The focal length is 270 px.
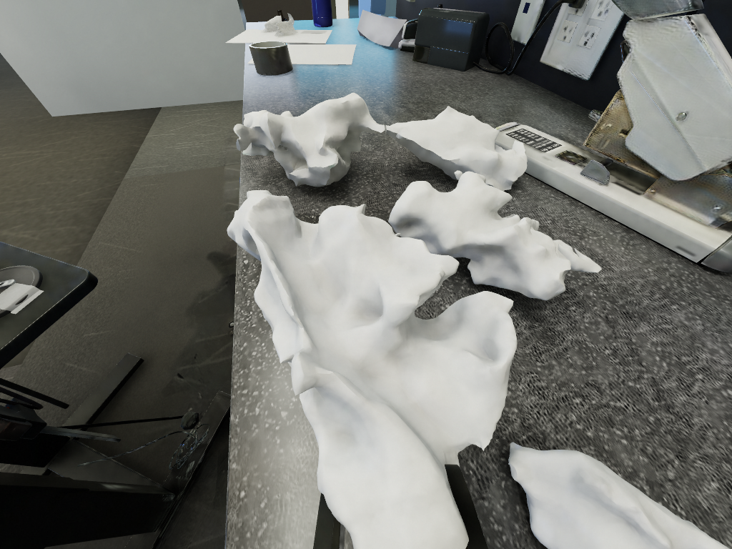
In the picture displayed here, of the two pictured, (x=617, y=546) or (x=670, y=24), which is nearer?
(x=617, y=546)

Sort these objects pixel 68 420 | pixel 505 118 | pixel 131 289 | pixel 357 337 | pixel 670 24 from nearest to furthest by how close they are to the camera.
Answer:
1. pixel 357 337
2. pixel 670 24
3. pixel 505 118
4. pixel 68 420
5. pixel 131 289

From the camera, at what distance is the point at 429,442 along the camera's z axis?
0.298ft

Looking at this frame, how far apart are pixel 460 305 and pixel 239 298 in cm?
18.8

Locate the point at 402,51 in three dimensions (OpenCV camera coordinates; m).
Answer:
(0.106, -0.652, 0.793)

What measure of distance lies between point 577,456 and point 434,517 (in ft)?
0.328

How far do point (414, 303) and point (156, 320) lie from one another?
1.466 m

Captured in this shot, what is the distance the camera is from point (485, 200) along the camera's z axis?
0.721 feet

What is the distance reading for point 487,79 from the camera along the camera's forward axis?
62.8 cm

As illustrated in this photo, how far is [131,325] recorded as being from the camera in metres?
1.179

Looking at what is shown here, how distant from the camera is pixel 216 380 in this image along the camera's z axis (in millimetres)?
1026

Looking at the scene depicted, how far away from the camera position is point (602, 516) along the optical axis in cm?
11.5

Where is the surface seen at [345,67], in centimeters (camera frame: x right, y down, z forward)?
(-5.2, -52.5, 68.7)

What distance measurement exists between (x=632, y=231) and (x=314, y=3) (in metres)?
1.248

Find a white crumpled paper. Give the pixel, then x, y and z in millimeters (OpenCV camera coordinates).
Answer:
(323, 298), at (-20, 11, 127)

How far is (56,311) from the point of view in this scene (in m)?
0.360

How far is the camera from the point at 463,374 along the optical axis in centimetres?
10.2

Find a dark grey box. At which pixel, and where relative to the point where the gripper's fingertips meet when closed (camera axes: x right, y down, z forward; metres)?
[448, 33], offset (0.187, -0.643, 0.548)

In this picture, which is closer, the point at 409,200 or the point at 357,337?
the point at 357,337
